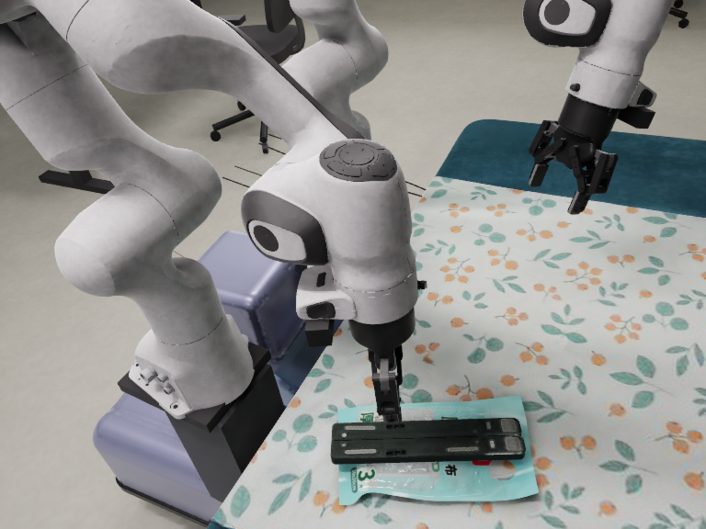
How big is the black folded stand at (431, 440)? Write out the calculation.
Physical span ≈ 27.1 cm
Endpoints: (331, 443), (522, 438)
Span in the image = √((522 - 331)² + (443 - 438)²) = 191 px
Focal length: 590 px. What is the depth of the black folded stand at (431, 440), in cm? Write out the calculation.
Distance = focal length · physical span / span in the image = 590 · 27.1 / 191 = 83.7 cm
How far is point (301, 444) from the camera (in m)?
0.902
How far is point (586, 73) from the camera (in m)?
0.802
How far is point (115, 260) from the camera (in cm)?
70.7
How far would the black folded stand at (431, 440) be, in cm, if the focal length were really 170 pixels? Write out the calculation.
Distance = focal length · physical span / span in the image = 170 · 27.1 / 191 = 24.1 cm
